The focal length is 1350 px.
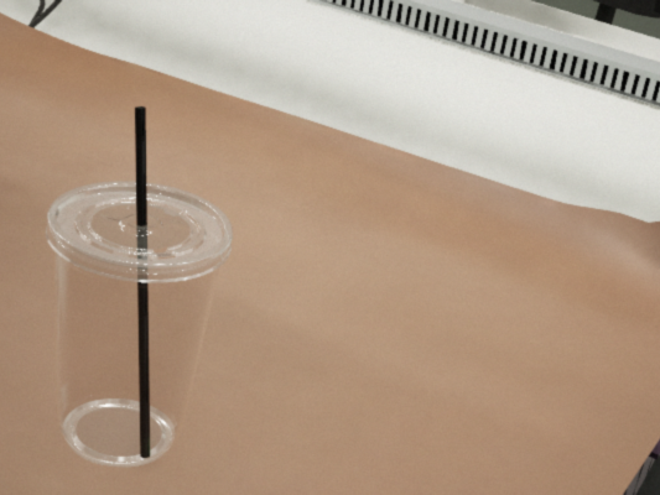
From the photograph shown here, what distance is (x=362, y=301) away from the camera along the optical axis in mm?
1001

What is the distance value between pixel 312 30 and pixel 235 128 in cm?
40.5

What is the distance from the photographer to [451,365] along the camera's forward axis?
938 millimetres

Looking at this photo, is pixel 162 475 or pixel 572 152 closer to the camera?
pixel 162 475

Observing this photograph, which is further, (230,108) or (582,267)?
(230,108)

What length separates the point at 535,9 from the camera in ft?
6.011

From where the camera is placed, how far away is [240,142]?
3.962 feet

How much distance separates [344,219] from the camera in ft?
3.675

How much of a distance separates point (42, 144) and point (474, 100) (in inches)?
20.14

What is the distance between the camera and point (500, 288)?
41.47 inches

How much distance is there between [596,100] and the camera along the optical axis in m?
1.531

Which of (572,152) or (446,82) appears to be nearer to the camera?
(572,152)

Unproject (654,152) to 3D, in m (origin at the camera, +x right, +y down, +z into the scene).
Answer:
(0.340, -0.099, 1.411)

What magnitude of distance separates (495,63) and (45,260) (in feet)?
2.516

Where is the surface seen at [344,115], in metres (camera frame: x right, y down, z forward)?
(0.015, -0.133, 1.365)

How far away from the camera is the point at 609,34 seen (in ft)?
5.848

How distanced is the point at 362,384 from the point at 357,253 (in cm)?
19.1
